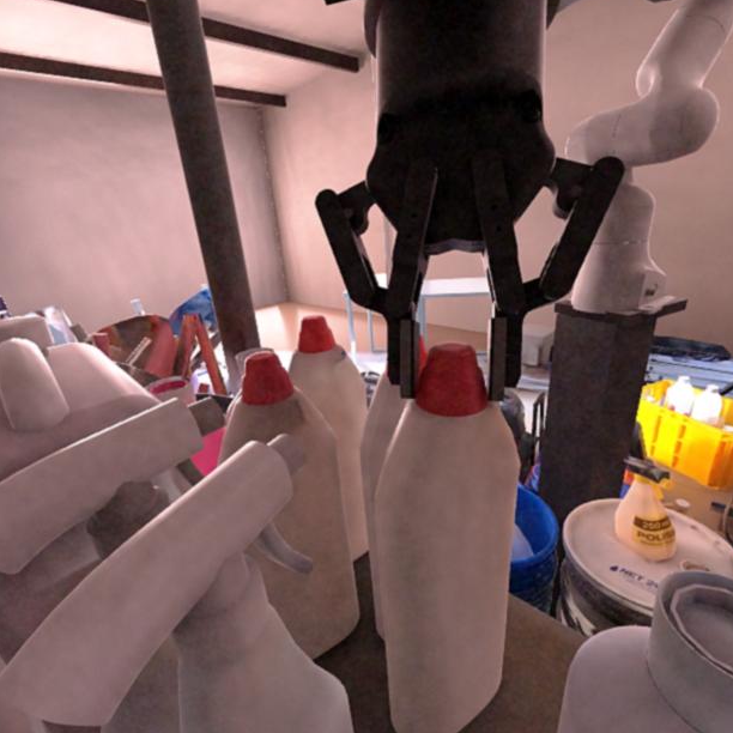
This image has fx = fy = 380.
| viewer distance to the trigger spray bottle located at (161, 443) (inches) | 6.3 |
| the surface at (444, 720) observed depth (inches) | 9.4 |
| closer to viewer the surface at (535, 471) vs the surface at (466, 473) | surface at (466, 473) |
